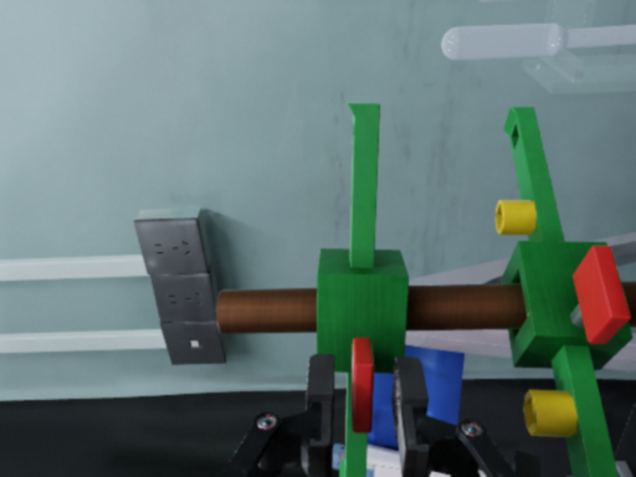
The estimated depth of the large dropper located at (x=456, y=45) from the camera is 24.3 cm.
The distance from the camera to the clear dropper stand located at (x=547, y=70) is 25.5 cm.
Along the camera's viewing axis, the green block located at (x=560, y=324) is 17.6 cm out.
